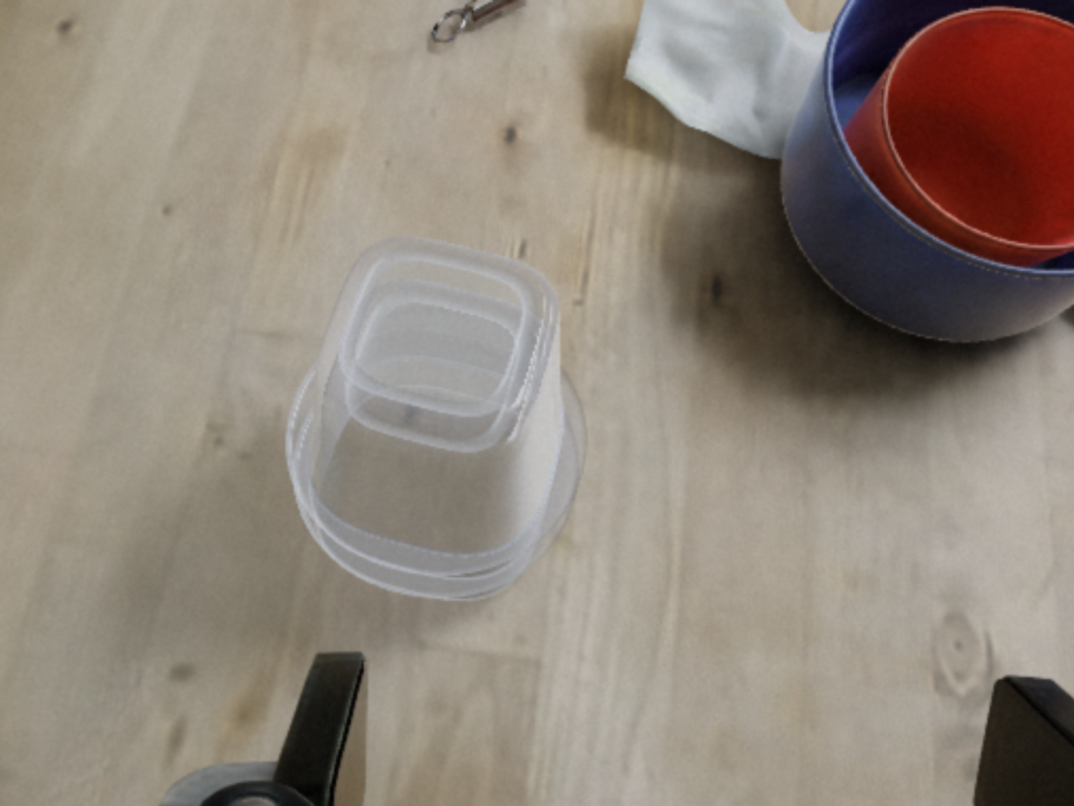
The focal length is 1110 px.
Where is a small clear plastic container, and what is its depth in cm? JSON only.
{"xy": [474, 379], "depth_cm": 22.8}
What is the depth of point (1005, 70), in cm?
31.8
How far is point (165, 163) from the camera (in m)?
0.351
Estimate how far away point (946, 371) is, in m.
0.324
